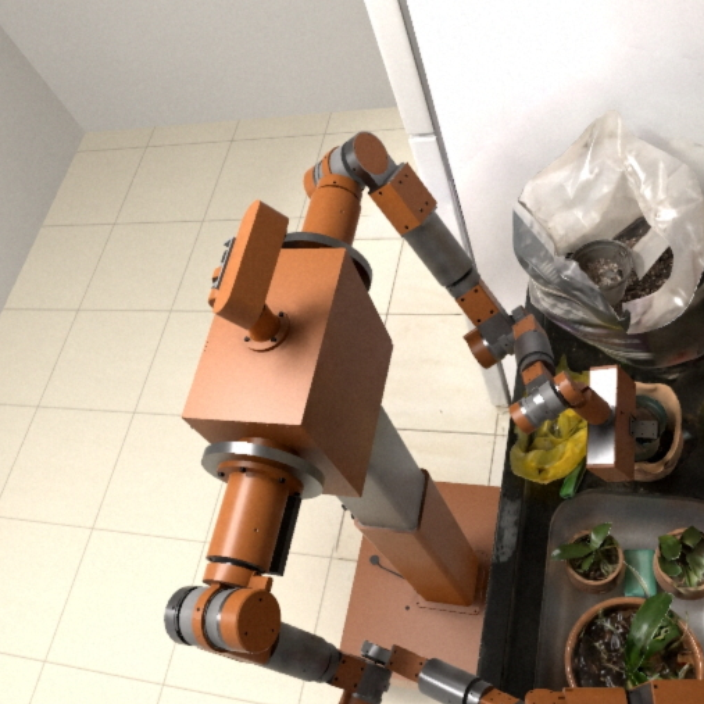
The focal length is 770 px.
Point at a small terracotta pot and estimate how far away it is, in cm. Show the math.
Pixel: (585, 570)
Edge pixels: (577, 533), (603, 594)
Apparent size = sqrt((603 - 577)**2 + (594 - 533)**2) = 66 px
Actual size ~ 11.6 cm
Distance = focal length * actual size / apparent size = 770 * 11.6 / 66 = 135.3 cm
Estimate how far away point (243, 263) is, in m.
0.86
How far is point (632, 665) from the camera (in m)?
1.26
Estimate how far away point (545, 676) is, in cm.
136.5
